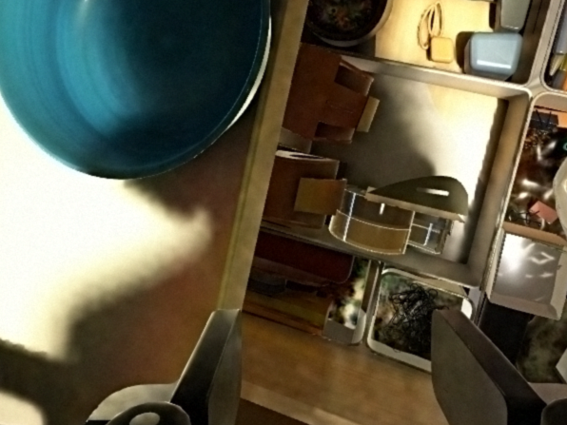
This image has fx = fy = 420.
How far is the spot at pixel (124,47) from where the picture was taken? Use a full sentence. In camera coordinates, the spot at pixel (124,47) has a depth of 193 mm.
Tool tip moves 70 mm along its heading. Still short of the blue bowl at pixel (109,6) afterwards? Write 1 for yes and 0 for no. 1
Is the blue bowl to the gripper's left or to its right? Use a full sentence. In the photo, the blue bowl is found to the left of the gripper.
Say the move that gets the fingers lined up with the spot at pixel (164,125). Use a full sentence. The planar move that aligns the end effector with the spot at pixel (164,125) is 71 mm to the left and 56 mm up.
